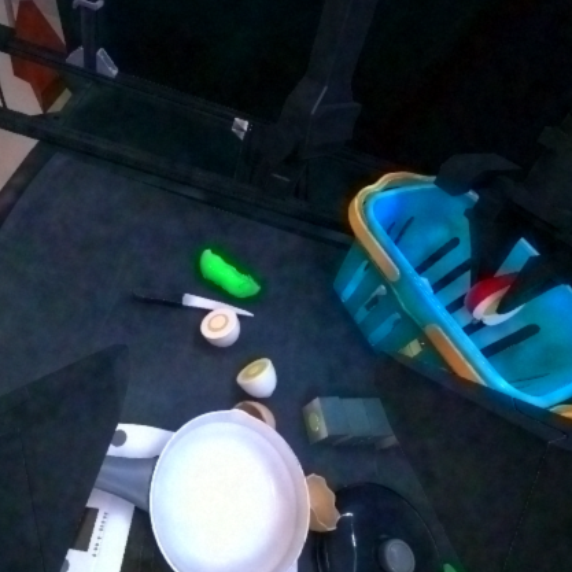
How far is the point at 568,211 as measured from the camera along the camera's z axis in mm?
311

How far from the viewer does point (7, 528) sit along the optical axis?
49mm

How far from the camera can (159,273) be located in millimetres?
419

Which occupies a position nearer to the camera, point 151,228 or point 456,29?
point 151,228

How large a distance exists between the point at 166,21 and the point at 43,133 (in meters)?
0.238

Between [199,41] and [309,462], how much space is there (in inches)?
22.69

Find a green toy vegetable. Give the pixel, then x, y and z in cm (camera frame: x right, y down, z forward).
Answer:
(211, 261), at (-9.3, -2.6, 42.1)

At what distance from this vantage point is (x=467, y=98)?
62.2cm

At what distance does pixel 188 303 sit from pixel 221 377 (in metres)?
0.087

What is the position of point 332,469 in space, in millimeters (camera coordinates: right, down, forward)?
(34, 176, 376)

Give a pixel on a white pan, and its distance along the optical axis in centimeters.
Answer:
(232, 527), 27.6 centimeters

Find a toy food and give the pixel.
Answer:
(482, 294)

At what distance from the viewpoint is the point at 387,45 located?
1.939ft

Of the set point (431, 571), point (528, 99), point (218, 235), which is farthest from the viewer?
point (528, 99)

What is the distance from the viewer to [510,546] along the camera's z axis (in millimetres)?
72

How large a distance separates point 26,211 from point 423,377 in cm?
45.9

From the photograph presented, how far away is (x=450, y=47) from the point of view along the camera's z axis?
580 millimetres

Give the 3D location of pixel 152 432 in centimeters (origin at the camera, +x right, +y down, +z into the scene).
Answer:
(-11.4, 12.0, 29.2)

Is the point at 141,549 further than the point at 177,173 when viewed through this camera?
No

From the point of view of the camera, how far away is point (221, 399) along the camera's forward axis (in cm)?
36.7
